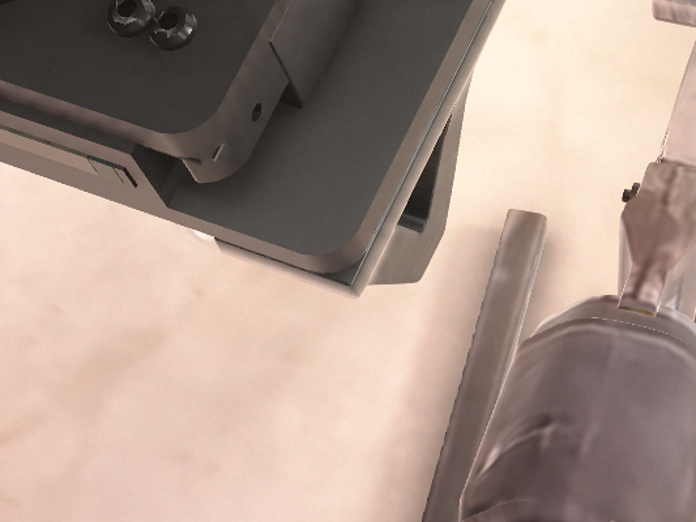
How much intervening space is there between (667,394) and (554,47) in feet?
0.80

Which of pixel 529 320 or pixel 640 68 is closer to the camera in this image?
pixel 529 320

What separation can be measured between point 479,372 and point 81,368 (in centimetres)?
11.6

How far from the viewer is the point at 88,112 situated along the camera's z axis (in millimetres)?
248

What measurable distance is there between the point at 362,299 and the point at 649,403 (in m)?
0.18

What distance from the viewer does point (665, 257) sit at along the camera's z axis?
0.45 metres

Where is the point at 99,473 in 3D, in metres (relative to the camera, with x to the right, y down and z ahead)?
(-0.069, 0.059, 0.572)

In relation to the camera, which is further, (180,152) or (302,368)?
(302,368)

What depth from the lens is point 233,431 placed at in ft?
1.89

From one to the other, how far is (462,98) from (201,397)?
0.920 ft

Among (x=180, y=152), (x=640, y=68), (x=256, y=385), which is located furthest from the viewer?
(x=640, y=68)

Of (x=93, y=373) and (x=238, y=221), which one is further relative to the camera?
(x=93, y=373)

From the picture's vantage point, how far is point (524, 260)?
58.9cm

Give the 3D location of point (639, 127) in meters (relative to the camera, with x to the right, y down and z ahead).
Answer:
(0.090, -0.041, 0.629)

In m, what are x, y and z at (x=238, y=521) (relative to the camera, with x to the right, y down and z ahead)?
(-0.030, 0.071, 0.559)

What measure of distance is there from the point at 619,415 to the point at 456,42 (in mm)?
174

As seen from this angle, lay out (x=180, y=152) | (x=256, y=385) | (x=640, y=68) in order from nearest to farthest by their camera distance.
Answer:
(x=180, y=152) < (x=256, y=385) < (x=640, y=68)

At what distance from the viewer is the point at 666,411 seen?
42.5 centimetres

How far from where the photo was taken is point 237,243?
263 millimetres

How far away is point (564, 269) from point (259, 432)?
0.10 meters

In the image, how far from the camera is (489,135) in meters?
0.63

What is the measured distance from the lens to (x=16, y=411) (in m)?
0.59

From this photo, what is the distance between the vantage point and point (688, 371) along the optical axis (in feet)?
1.43
